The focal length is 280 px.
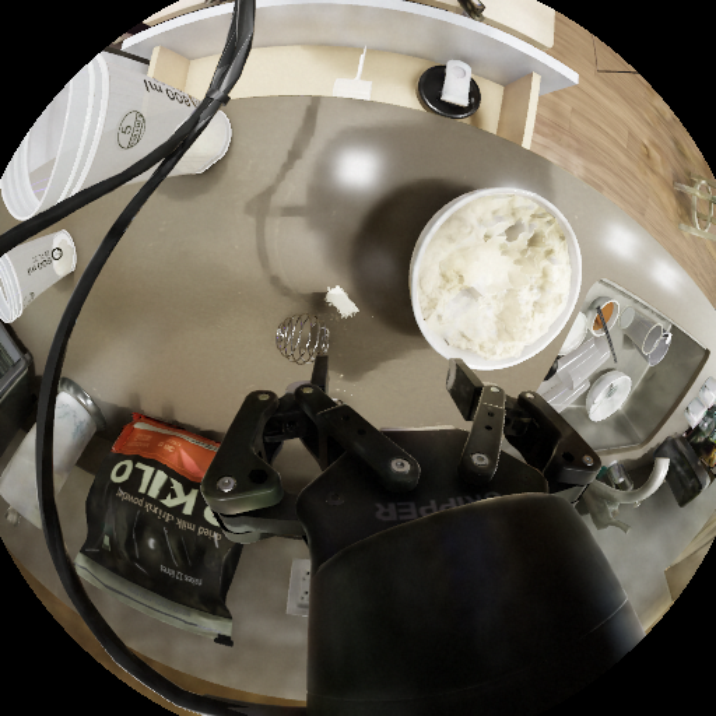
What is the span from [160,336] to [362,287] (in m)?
0.275

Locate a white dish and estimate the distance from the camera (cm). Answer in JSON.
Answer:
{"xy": [623, 390], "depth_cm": 56.6}

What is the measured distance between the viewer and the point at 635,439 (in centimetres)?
55.1

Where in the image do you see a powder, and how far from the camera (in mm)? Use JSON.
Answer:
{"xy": [518, 238], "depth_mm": 182}

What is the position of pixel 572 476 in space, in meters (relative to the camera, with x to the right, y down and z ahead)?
(0.078, 0.043, 0.072)

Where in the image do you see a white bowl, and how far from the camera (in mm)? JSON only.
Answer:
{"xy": [418, 251], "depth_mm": 183}

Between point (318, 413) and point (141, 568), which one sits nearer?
point (318, 413)

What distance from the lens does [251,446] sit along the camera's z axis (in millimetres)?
82

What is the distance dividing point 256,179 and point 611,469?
103.3 centimetres

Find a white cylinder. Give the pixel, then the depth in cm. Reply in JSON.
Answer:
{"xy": [87, 400], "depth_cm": 37.7}

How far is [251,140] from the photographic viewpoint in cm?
18.2

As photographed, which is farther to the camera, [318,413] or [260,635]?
[260,635]

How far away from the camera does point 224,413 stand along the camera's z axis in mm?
382

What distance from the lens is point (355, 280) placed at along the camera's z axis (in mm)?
266

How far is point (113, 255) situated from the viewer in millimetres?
232

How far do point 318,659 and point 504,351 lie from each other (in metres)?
0.259

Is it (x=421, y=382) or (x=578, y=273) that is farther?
(x=421, y=382)

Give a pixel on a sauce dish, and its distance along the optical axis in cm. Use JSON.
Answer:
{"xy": [607, 311], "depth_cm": 44.5}

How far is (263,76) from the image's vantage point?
0.237 m

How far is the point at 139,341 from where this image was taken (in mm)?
307

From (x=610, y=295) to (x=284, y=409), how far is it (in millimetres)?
728

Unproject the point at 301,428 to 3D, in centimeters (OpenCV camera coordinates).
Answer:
(-2.5, 3.1, 11.7)
